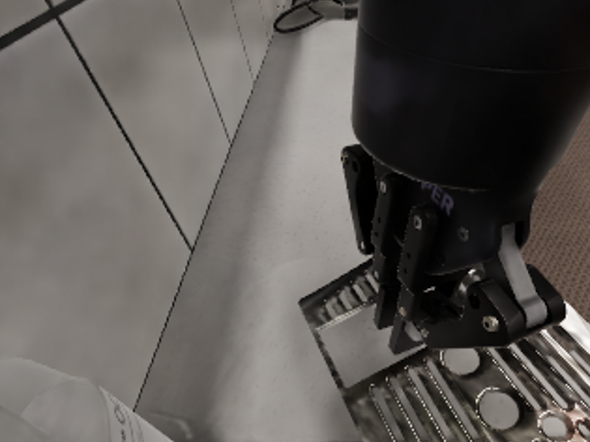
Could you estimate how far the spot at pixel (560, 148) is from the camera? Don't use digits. one hundred seven millimetres
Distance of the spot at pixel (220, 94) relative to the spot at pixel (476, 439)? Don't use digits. four hundred seventy-seven millimetres
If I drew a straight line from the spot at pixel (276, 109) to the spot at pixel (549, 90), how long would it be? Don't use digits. five hundred forty-two millimetres
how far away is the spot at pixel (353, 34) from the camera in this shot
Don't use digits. eight hundred seventeen millimetres
